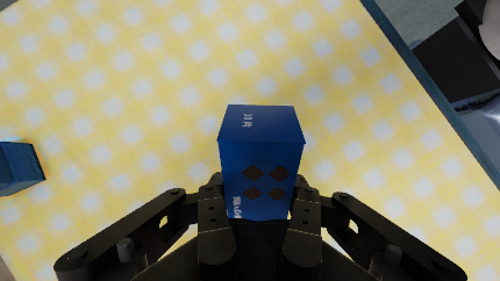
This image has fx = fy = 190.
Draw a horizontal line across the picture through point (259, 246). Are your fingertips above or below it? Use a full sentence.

In the picture, the fingertips are above point (259, 246).

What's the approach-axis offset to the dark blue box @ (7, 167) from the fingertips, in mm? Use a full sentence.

The gripper's remaining advance to be level with the dark blue box @ (7, 167) is 103 millimeters.

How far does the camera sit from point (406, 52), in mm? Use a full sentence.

In this image, the depth of point (406, 52) is roughly 314 millimeters.

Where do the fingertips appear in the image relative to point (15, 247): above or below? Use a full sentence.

In the image, the fingertips are above point (15, 247).

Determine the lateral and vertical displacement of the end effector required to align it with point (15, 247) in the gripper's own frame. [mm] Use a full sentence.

Depth aside, aligning with point (15, 247) needs a move of 383 millimeters to the left and 164 millimeters down.

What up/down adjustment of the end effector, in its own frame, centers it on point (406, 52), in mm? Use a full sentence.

The up/down move of the end effector in its own frame that lines it up with point (406, 52) is 136 millimeters up.

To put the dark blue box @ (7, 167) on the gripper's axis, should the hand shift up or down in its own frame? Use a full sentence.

In gripper coordinates, the vertical direction toward the dark blue box @ (7, 167) is down.

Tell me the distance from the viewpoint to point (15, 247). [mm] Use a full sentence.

The estimated depth of point (15, 247) from the camera is 301 millimeters.

